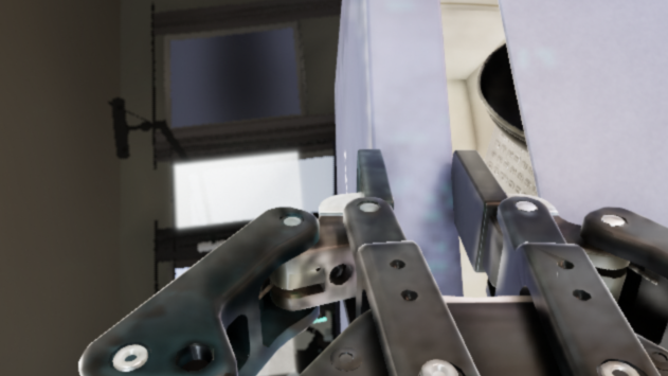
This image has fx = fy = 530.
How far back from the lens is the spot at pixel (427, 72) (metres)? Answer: 0.179 m
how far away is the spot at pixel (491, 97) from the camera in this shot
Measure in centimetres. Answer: 31.7 cm
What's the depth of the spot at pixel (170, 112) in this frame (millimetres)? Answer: 517 mm
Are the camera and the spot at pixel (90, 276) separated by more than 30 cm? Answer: Yes
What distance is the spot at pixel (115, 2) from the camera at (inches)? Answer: 21.8 in
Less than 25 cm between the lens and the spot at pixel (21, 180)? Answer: No
